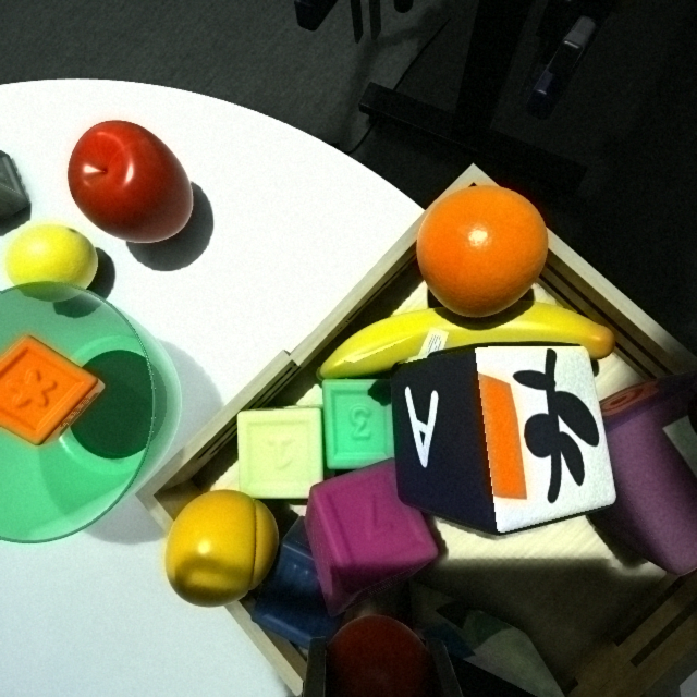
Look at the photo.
Ignore everything else; how wide is the yellow orange fruit near (243, 549)?
About 59 mm
please estimate depth for the large orange fruit near (473, 240)
About 200 mm
Given the magenta cube near (369, 541) and the orange block near (31, 374), return the one closer to the camera.
The magenta cube
